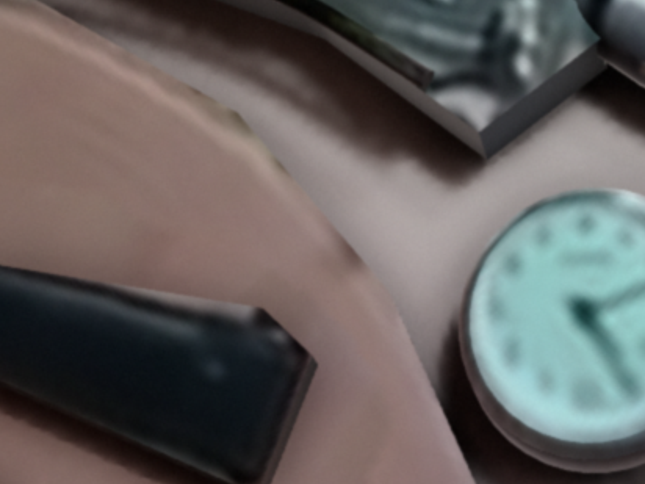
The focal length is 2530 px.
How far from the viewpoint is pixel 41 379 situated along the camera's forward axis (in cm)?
22.8

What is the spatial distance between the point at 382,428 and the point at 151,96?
4.0 centimetres

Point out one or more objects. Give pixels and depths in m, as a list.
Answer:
- small round watch [644,317]: 0.222 m
- black clip [235,401]: 0.224 m

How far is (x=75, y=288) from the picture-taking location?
0.756ft

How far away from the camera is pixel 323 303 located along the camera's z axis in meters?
0.229

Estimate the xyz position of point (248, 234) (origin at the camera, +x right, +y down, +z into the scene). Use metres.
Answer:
(-0.007, -0.001, 0.233)

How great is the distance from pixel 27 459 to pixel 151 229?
24mm

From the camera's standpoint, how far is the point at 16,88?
9.52 inches

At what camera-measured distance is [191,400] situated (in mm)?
225

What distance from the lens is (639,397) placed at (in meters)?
0.220

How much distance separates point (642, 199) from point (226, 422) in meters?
0.042

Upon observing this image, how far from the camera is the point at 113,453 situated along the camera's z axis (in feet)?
0.748

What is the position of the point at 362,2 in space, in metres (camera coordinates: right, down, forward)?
(0.004, -0.022, 0.236)

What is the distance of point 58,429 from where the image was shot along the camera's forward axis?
230mm
